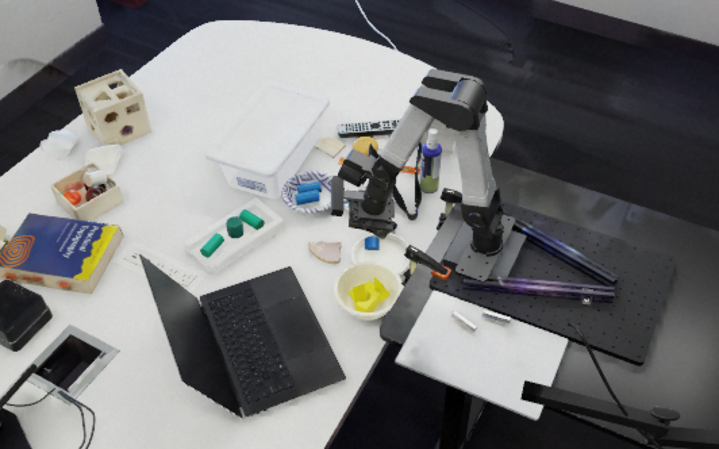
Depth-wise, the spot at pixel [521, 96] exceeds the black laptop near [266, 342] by 178 cm.
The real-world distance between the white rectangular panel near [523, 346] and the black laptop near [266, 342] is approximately 56 cm.
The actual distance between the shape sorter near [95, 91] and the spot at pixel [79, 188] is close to 28 cm.
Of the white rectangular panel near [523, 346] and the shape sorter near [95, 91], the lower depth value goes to the white rectangular panel.
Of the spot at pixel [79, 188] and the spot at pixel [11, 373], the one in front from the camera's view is the spot at pixel [11, 373].
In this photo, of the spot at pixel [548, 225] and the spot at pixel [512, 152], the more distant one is the spot at pixel [512, 152].
